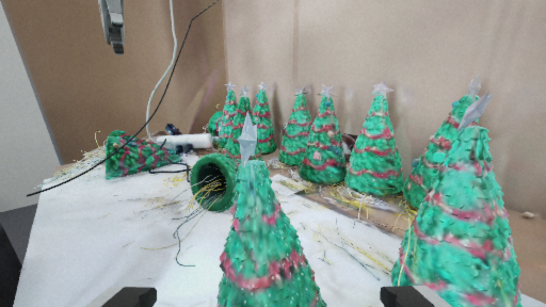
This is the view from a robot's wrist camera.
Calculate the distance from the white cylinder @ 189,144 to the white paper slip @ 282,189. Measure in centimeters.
37.1 centimeters

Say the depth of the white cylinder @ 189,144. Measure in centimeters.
70.1 centimeters

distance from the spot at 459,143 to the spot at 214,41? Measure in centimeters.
116.9 centimeters

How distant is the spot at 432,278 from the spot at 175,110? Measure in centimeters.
111.4 centimeters

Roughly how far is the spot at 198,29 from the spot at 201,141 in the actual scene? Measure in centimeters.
67.8 centimeters

